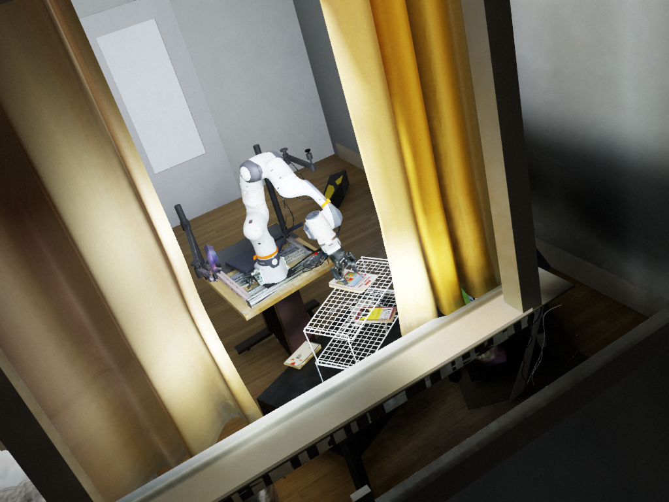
In camera coordinates, the beige book seen at [302, 353] has a depth of 3.10 meters.
Measured from the camera, the closer of point [257, 182] and point [304, 309] is point [257, 182].
From the lens, point [541, 387] is about 3.13 meters away.
Point [241, 295] lies at roughly 3.14 meters from the camera.
Along the camera's viewing axis, point [300, 326] is 3.43 meters out.
Point [247, 300] is at a depth of 3.08 meters.
